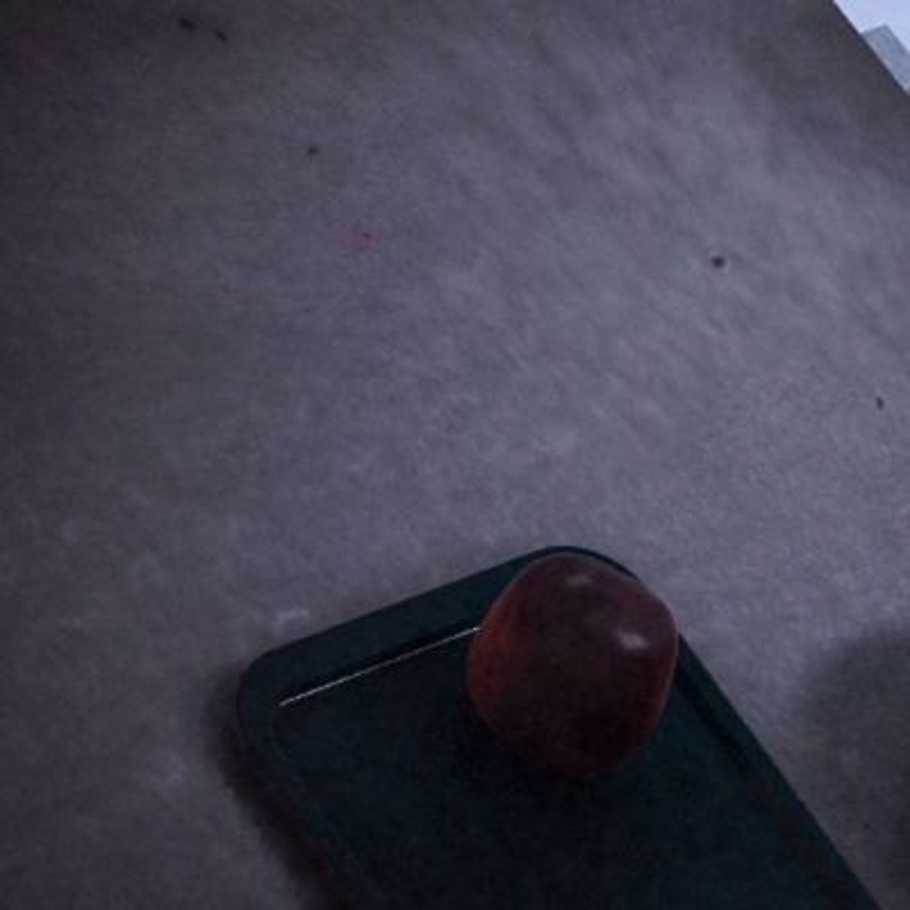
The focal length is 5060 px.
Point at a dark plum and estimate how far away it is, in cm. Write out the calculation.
Position in the image: (604, 640)
Edges: (525, 759), (619, 571)
Size in pixels = √((619 - 525)² + (759 - 571)²) = 210 px
Actual size ≈ 6.5 cm
Depth = focal length × actual size / size in pixels = 5060 × 6.5 / 210 = 156.6 cm
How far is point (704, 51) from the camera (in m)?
1.82
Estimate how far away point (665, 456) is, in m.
1.69
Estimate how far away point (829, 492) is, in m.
1.72
